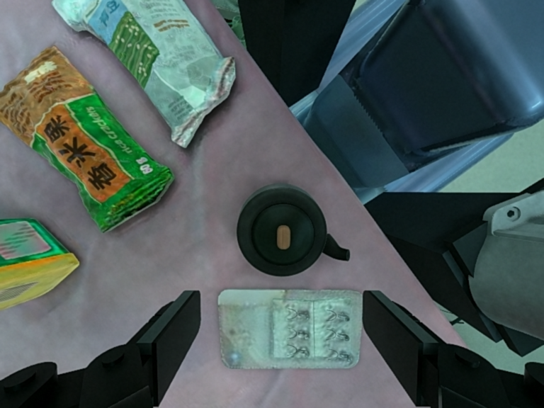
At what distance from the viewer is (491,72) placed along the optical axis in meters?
0.199

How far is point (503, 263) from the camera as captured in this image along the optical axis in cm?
20.2

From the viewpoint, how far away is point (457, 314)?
290mm

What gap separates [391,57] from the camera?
270mm

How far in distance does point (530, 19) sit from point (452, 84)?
0.224 ft

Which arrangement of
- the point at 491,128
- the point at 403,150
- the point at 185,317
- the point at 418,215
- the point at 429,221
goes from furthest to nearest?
the point at 403,150, the point at 418,215, the point at 429,221, the point at 491,128, the point at 185,317

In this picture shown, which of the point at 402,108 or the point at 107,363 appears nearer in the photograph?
the point at 107,363

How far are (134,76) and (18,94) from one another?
0.397 ft

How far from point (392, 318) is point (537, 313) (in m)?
0.238

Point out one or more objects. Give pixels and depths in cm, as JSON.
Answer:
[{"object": "black lid", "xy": [283, 226], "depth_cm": 16.3}, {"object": "green box", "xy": [23, 246], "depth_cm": 19.9}, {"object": "white snack bag", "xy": [185, 98], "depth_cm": 20.0}, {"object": "black container", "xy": [257, 205], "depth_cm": 17.7}]

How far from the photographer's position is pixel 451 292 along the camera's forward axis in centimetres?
26.7

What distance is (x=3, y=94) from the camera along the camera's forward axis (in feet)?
0.692

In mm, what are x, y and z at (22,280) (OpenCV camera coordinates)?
(-246, 76, 185)

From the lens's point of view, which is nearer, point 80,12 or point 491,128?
point 80,12

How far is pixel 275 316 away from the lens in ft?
0.764

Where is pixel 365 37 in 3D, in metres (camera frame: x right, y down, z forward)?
(0.275, -0.486, 0.550)

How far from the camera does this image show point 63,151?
187 mm

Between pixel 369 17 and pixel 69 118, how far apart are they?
73.5 cm
